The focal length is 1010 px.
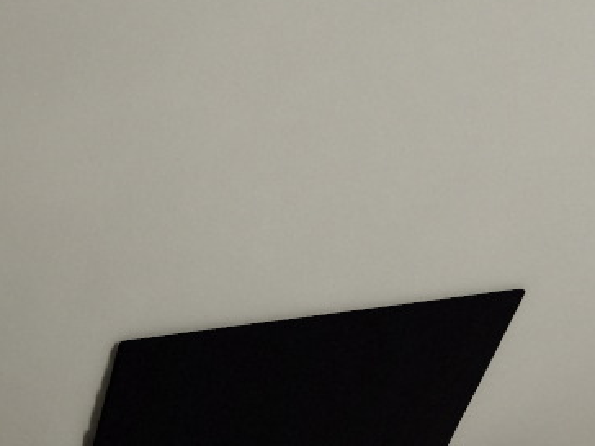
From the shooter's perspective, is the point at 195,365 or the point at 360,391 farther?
the point at 360,391

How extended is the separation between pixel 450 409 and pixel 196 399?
1.161 ft

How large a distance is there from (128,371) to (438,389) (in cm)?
39.7

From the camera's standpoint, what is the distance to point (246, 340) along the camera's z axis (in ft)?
3.03

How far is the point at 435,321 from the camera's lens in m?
1.04

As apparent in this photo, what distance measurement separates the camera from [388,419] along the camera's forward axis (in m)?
1.12

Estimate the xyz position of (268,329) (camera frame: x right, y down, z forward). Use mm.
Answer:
(-25, 97, 927)

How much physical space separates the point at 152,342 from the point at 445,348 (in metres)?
0.35

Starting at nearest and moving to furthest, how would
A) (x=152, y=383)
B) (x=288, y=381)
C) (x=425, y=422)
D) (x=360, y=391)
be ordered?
(x=152, y=383), (x=288, y=381), (x=360, y=391), (x=425, y=422)

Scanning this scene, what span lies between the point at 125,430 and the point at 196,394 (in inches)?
2.72

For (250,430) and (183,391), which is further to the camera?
(250,430)

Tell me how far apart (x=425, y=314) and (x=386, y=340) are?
0.157 feet

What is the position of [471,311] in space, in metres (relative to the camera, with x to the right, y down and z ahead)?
(0.184, 0.094, 1.062)

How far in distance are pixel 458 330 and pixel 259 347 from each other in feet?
0.81

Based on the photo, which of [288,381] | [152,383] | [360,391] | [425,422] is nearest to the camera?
[152,383]

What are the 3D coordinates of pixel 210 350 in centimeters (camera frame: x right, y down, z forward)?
(-7.6, 11.3, 90.9)

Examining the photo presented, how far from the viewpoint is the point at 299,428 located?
1.05m

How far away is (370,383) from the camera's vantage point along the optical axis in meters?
1.06

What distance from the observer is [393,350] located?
3.413 feet

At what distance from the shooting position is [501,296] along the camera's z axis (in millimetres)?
1071

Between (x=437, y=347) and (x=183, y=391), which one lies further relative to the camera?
(x=437, y=347)

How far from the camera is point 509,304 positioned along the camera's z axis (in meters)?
1.09

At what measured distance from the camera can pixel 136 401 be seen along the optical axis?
90.7 cm
